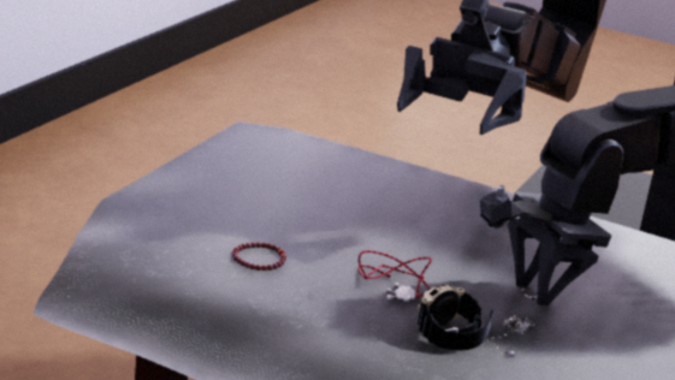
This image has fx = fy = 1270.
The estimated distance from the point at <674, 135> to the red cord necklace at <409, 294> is one foot.
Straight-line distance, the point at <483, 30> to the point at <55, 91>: five feet.
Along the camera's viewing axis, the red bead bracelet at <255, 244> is five feet out.
